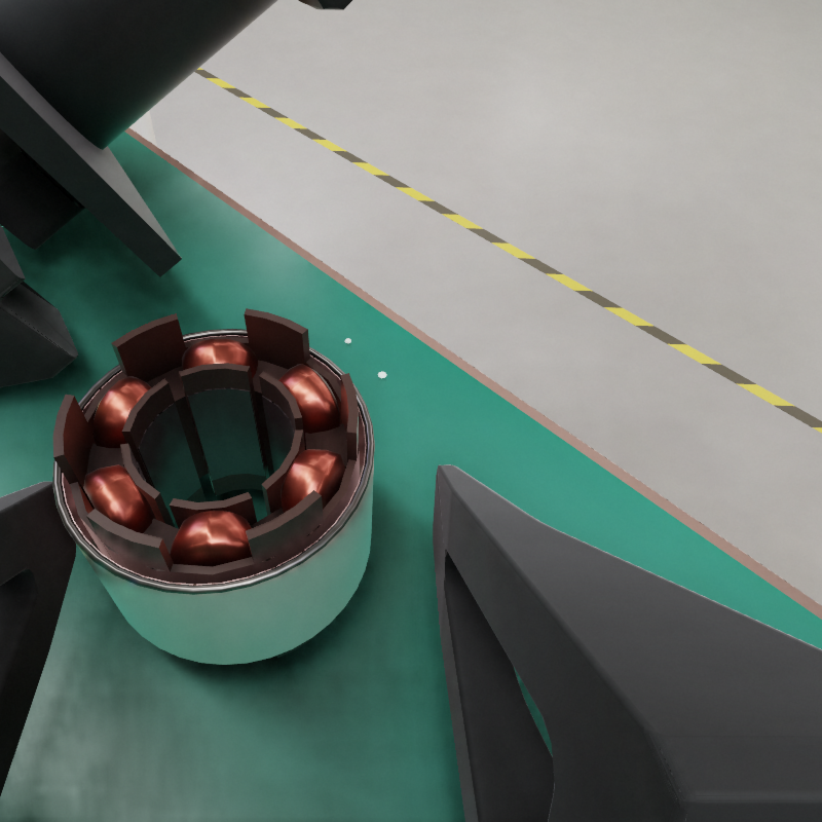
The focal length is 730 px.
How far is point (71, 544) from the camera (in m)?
0.117
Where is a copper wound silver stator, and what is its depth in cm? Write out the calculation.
Pixel: (230, 379)
Endpoints: (209, 663), (216, 329)
Size in pixels = √((216 − 209)² + (663 − 329)²) = 334 px
Real size ≈ 5.0 cm
Distance from the camera = focal length × real size / size in pixels = 730 × 5.0 / 334 = 10.9 cm
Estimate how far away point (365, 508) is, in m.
0.103
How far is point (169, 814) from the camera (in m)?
0.106
